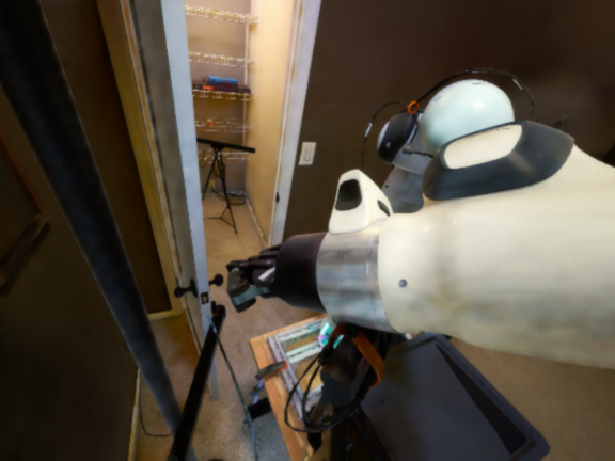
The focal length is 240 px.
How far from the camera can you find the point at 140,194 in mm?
1035

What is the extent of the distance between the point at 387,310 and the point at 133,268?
151.6cm

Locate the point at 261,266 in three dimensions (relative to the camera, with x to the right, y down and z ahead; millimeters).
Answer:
(-55, 39, 262)

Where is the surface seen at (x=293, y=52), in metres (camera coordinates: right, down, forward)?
(-0.078, -0.732, 1.010)

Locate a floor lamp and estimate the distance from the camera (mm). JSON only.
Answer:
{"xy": [22, 77], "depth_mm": 76}

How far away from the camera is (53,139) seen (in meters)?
0.090

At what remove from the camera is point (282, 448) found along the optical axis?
1209 mm

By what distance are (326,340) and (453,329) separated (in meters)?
0.767

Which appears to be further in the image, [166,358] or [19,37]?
[166,358]

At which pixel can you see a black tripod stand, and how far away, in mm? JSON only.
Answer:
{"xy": [249, 149], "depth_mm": 2017}

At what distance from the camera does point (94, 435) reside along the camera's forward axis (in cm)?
71.1

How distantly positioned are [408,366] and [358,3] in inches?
49.81

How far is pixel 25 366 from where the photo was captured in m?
0.451

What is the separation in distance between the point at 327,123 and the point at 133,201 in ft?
3.287

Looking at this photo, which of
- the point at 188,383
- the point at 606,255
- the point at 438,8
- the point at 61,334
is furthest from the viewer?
the point at 188,383

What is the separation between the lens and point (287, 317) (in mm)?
1800

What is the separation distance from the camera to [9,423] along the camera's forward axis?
0.399 m

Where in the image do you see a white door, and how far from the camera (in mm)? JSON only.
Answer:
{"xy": [182, 162], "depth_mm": 489}

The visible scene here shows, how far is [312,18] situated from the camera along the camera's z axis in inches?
36.77

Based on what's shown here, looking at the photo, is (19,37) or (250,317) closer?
(19,37)
